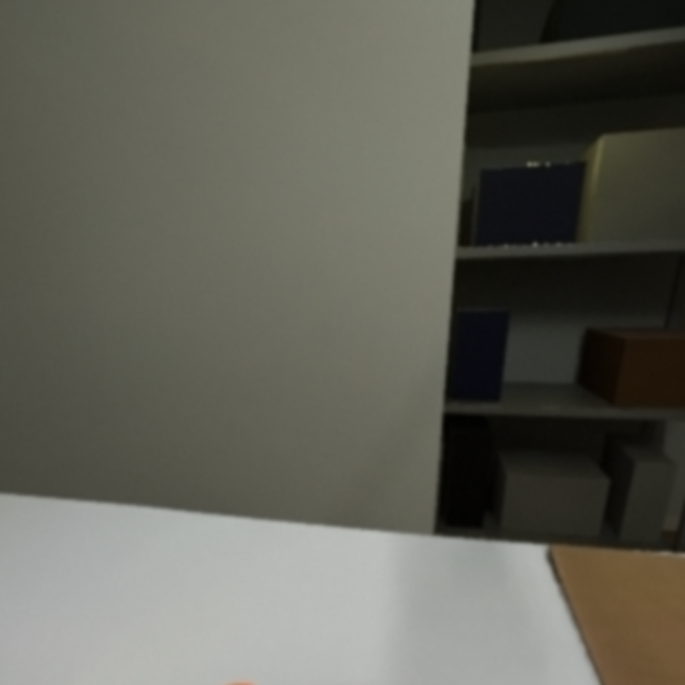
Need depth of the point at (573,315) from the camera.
About 186.6 cm from the camera.
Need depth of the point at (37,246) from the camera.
About 73.0 cm from the camera.
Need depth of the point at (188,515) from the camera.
About 28.8 cm from the camera.
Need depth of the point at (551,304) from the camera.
About 187.5 cm from the camera.
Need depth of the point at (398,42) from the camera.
About 68.2 cm from the camera.
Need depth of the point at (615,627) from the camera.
About 18.7 cm from the camera.
